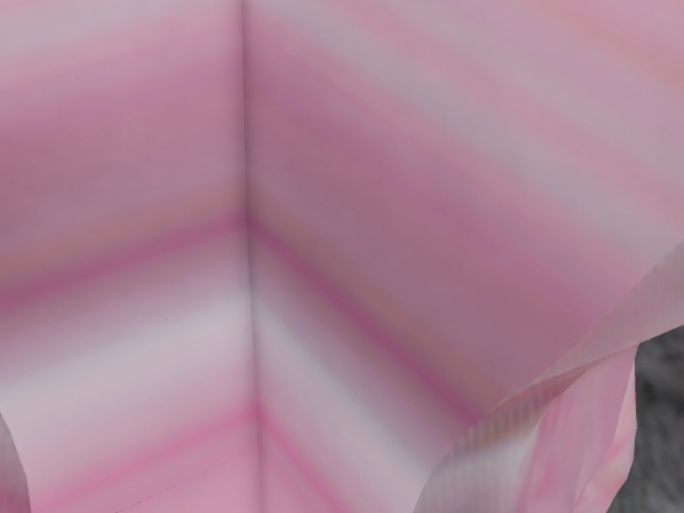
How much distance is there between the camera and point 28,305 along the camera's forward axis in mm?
82

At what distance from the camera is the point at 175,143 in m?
0.080

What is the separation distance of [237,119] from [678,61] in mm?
30

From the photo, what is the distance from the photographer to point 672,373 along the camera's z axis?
0.518 ft

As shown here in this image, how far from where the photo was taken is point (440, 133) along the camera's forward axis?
0.226 ft

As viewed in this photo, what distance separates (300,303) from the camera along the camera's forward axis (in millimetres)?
82

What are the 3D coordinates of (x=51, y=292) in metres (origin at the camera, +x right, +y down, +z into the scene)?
(-0.018, 0.002, 0.082)

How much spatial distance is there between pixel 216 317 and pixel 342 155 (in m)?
0.017

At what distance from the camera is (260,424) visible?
9.2 centimetres

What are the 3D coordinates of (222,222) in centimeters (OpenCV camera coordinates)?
(-0.7, -0.2, 8.3)

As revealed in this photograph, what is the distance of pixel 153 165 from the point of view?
80mm

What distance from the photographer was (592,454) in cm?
11.8

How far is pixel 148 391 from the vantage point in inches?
3.45

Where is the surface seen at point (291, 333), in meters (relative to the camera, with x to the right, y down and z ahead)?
(-0.003, 0.005, 0.084)
